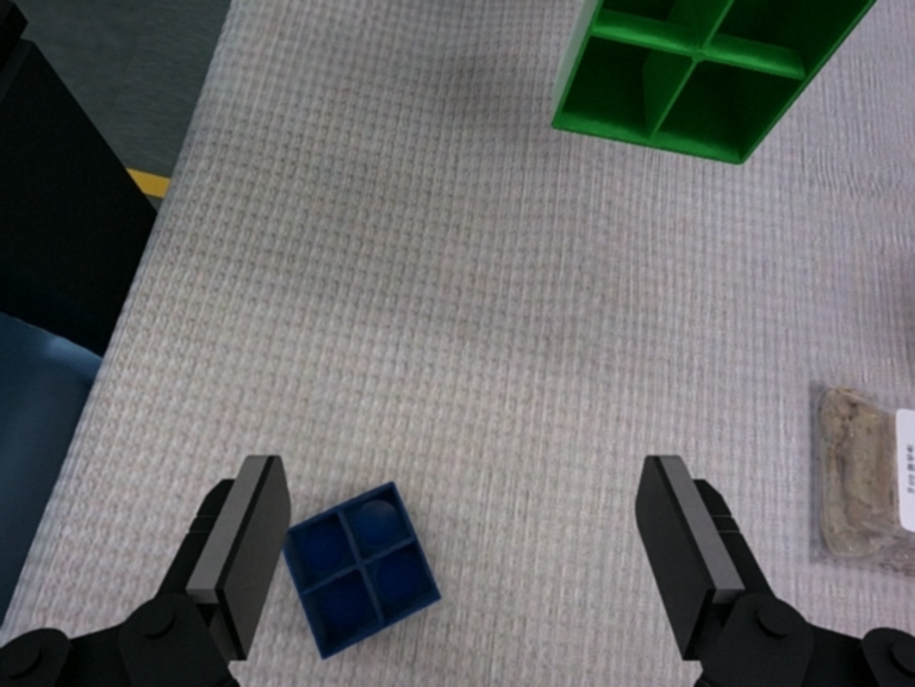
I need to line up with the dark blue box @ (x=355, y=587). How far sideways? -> 5.8 cm to the left, roughly.
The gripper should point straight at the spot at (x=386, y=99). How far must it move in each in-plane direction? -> Move the gripper 5.5 cm to the left and 3.2 cm up.
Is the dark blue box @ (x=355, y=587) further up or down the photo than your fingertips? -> In the photo, the dark blue box @ (x=355, y=587) appears further down.
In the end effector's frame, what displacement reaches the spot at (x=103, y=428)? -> Using the gripper's own axes, the move from the fingertips to the spot at (x=103, y=428) is 21.1 cm to the left, 12.0 cm down and 15.9 cm forward.
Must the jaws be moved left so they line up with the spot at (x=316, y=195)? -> yes
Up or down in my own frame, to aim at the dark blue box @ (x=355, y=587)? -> Down, in the image.
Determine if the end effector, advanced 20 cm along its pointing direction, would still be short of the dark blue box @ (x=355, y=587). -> no
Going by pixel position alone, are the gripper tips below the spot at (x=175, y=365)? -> Yes.
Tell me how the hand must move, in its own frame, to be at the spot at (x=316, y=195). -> The hand-frame displacement from the fingertips to the spot at (x=316, y=195) is 10.1 cm to the left, 2.1 cm down and 29.5 cm forward.
